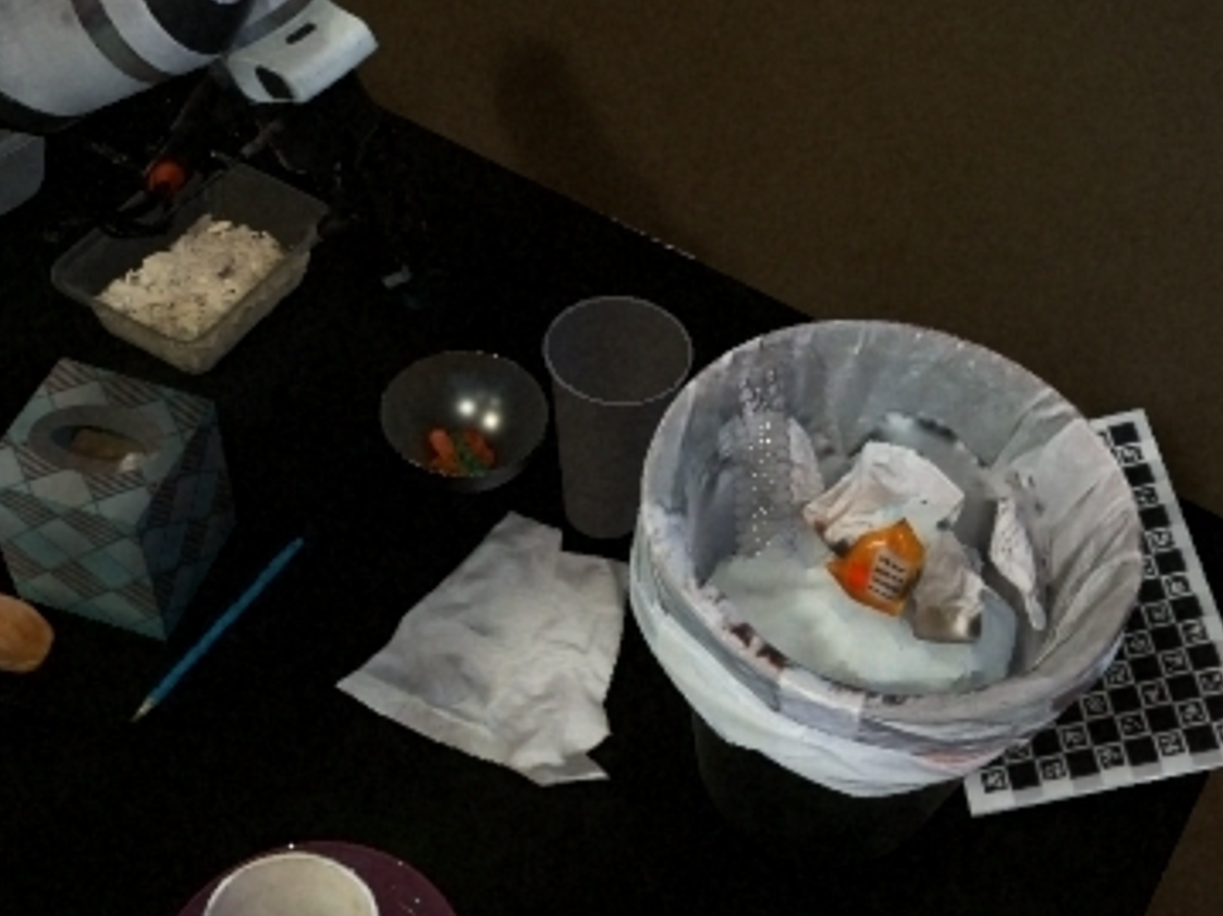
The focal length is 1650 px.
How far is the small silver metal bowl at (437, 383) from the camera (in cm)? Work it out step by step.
Real size: about 12.1 cm
Opposite edges: (382, 422), (547, 422)
Size in pixels = 547 - 382 = 165 px
Distance = focal length * real size / size in pixels = 1650 * 12.1 / 165 = 121.0 cm
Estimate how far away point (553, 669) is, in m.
1.129
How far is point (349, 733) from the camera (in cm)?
109.2
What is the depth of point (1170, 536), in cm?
118.3
